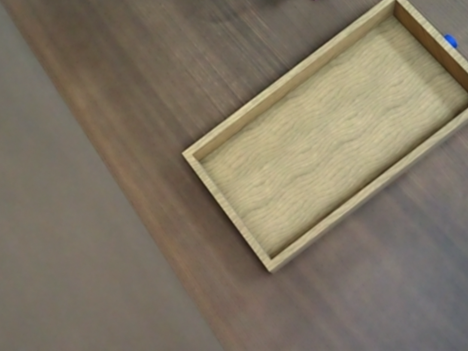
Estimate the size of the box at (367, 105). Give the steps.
True span ≈ 30.7 cm
Endpoints: (226, 214), (454, 39)
Apparent span = √((454 - 226)² + (214 - 39)²) = 287 px
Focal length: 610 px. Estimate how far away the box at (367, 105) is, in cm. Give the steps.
Distance from the camera = focal length · true span / apparent span = 610 · 30.7 / 287 = 65.3 cm
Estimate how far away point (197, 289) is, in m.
0.666
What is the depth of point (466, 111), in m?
0.625
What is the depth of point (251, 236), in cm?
62.8
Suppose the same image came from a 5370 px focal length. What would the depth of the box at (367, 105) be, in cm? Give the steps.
Distance from the camera = focal length · true span / apparent span = 5370 · 30.7 / 287 = 574.4 cm
